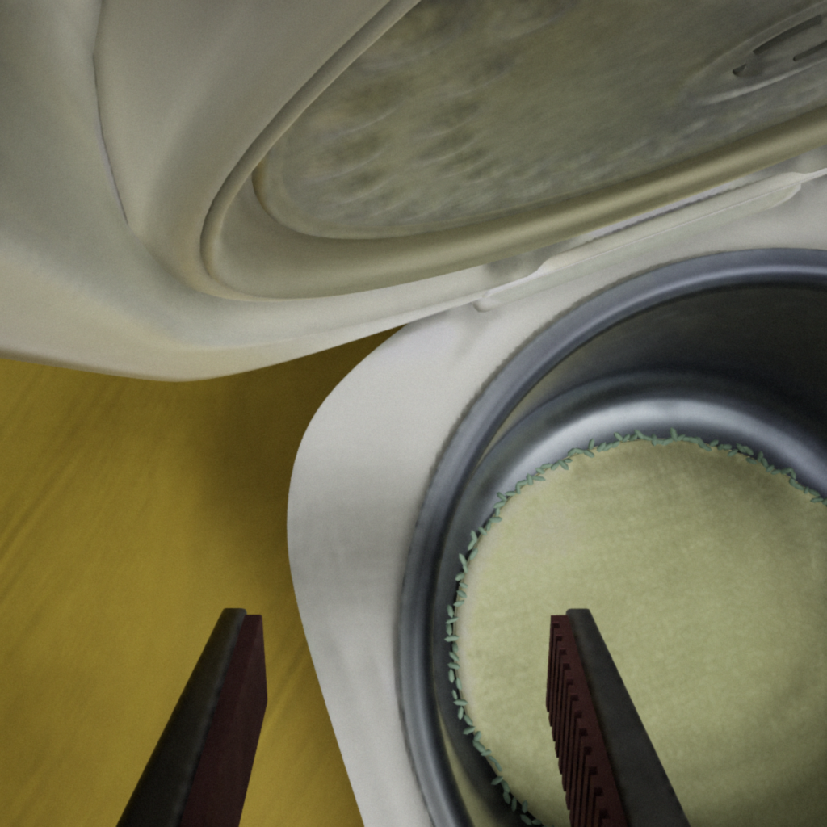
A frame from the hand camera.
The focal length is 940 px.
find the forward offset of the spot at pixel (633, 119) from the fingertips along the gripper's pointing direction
Approx. 17 mm

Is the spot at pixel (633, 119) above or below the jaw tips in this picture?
Above

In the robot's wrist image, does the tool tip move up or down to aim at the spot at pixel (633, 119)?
Up

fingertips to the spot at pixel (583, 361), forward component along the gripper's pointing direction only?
Approx. 124 mm

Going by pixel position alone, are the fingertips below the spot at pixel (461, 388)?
Yes

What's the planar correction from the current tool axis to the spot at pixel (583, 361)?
53 mm to the right, 18 mm up

